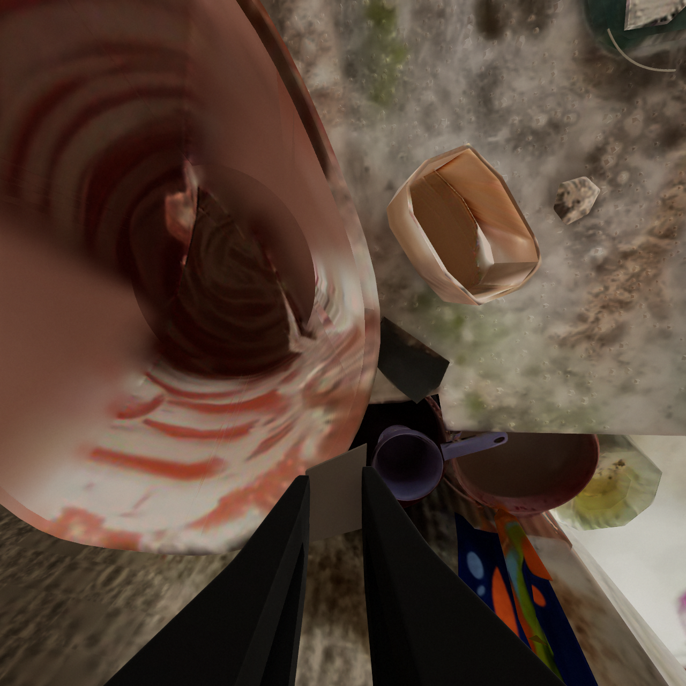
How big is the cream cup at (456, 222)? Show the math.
Actual span ~ 9.8 cm
Edge pixels: (423, 162), (498, 297)
Span in the image = sqrt((498 - 423)**2 + (297 - 162)**2) = 154 px
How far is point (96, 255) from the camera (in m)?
0.245
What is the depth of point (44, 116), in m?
0.172
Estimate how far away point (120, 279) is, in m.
0.274
